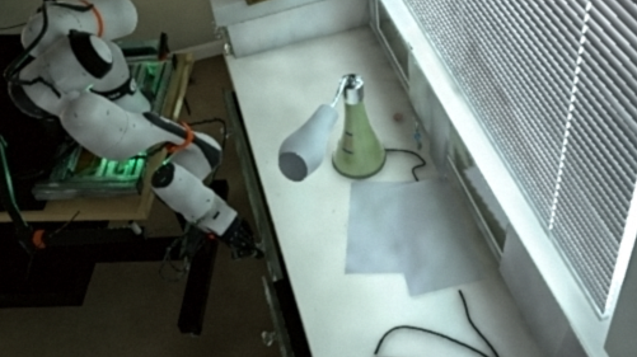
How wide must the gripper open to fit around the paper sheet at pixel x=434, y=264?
That'd be about 17 cm.
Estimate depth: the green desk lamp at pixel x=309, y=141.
Roughly 149 cm from the viewpoint.
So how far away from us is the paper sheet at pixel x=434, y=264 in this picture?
About 165 cm from the camera.
